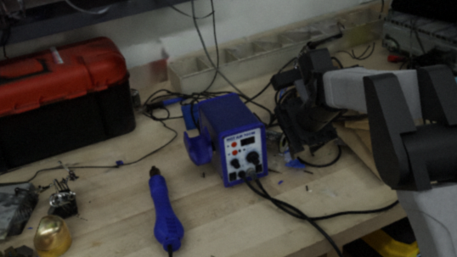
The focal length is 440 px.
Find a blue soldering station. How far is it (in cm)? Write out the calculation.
Position in the image: (228, 148)
Edges: (221, 95), (227, 187)
Apparent size = √((227 − 221)² + (187 − 95)²) = 92 px
Actual size ≈ 20.5 cm
Distance = focal length × actual size ÷ apparent size = 440 × 20.5 ÷ 92 = 98.0 cm
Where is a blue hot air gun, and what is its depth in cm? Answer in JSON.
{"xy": [164, 220], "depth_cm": 81.9}
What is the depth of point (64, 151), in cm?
112.6
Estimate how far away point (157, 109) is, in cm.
127.0
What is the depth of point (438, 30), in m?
1.236
